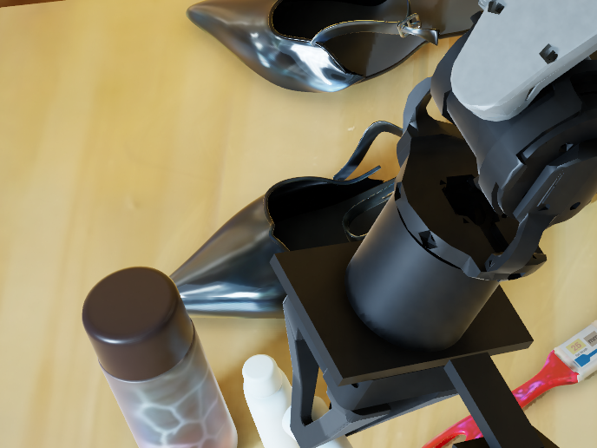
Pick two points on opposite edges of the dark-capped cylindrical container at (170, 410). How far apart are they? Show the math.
Real size: about 4.9 cm
Edges: (130, 429), (220, 389)
Size in the image = sqrt((220 - 130)^2 + (429 - 389)^2) = 98 px
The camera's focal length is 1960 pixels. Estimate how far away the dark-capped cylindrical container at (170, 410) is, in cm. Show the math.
Distance = focal length * real size / size in the image = 1960 * 4.9 / 98 = 98.0 cm
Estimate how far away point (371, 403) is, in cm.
82.1
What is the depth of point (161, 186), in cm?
114.7
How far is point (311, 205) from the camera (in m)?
1.098
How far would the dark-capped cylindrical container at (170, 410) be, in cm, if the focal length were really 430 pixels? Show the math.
Distance = focal length * real size / size in the image = 430 * 4.9 / 98 = 21.5 cm
